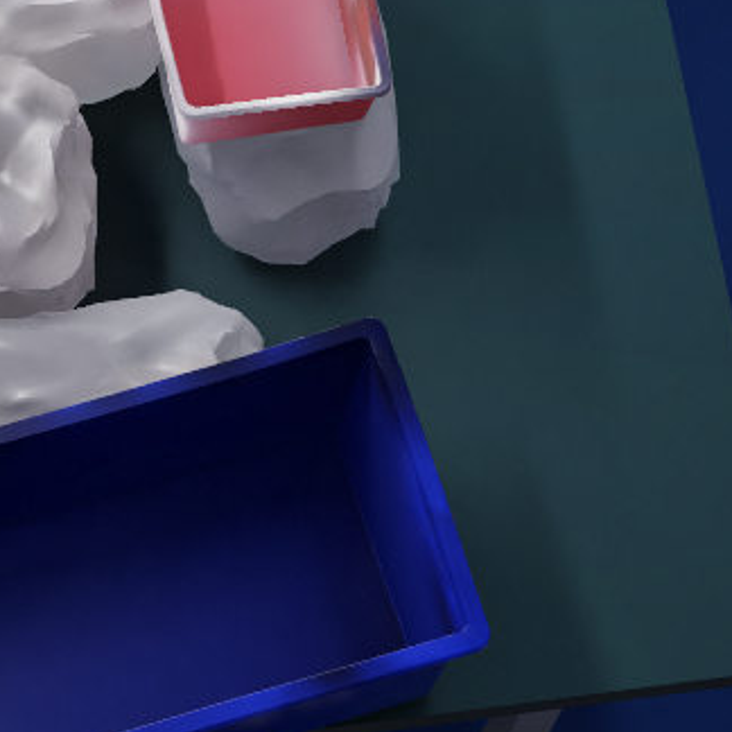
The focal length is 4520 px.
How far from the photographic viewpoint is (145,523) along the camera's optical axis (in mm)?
3475

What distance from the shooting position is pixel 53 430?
3313 millimetres

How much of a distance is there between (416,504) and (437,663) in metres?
0.13

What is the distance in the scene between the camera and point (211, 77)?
3453 mm

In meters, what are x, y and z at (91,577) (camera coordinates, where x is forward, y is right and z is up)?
(3.455, -0.209, -0.161)

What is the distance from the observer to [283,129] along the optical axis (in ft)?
11.29

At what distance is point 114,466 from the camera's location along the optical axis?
3.42 meters

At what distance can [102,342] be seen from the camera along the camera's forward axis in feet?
11.25

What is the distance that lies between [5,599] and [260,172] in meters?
0.38

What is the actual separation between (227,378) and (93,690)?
269 mm

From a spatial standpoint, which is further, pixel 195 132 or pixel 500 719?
pixel 500 719

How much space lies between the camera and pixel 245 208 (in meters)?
3.48

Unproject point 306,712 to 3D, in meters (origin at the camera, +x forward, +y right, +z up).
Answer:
(3.367, -0.045, -0.257)

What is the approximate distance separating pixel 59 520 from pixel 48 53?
0.36 meters

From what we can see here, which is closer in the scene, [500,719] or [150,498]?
[150,498]

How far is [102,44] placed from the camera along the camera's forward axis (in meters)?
3.48
